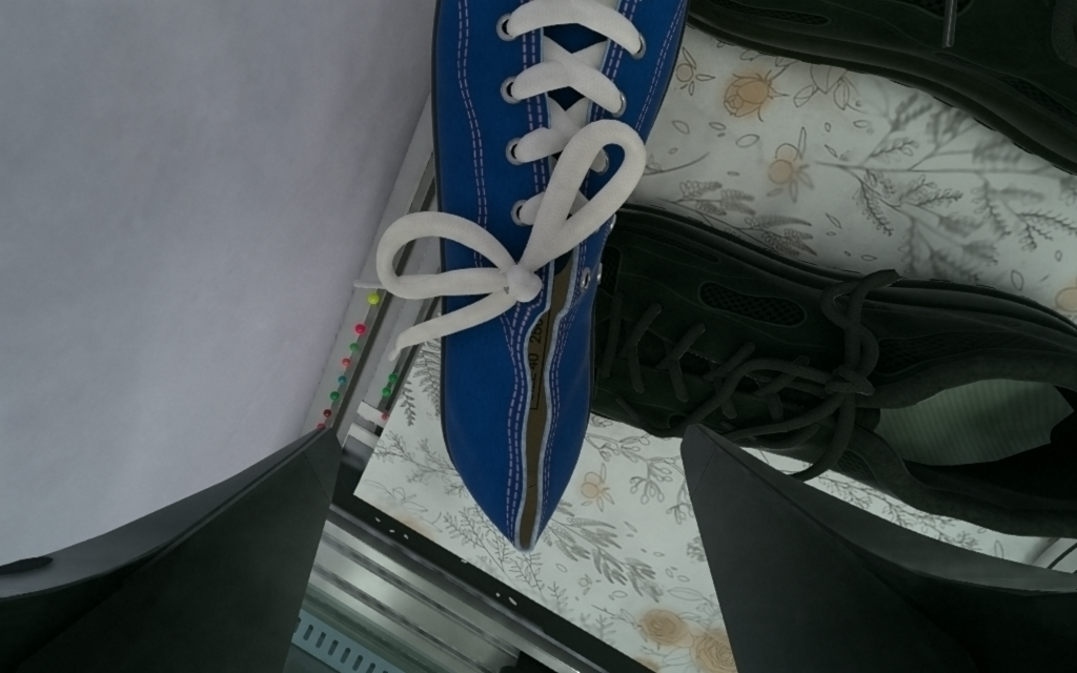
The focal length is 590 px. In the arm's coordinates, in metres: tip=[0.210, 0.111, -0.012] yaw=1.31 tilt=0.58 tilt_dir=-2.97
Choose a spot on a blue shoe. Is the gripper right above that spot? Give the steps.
Blue shoe: pixel (572, 127)
Going straight down, the gripper lands at: (560, 336)
Offset right in the picture ≈ 0.002 m
Offset up in the picture ≈ 0.066 m
Picture right, in the arm's axes = (cos(yaw), sin(yaw)) = (cos(1.31), sin(1.31)) = (0.258, 0.966)
Picture up, in the arm's axes = (-sin(yaw), cos(yaw)) = (-0.966, 0.258)
Move = offset right × picture right + offset up × picture up = 0.002 × (0.258, 0.966) + 0.066 × (-0.966, 0.258) = (-0.063, 0.019) m
Target = tip + move = (0.210, 0.111) + (-0.063, 0.019) = (0.147, 0.130) m
Length of the move = √((-0.063)² + 0.019²) = 0.066 m
Lined up (within 0.02 m)? 0.066 ≥ 0.02, so no
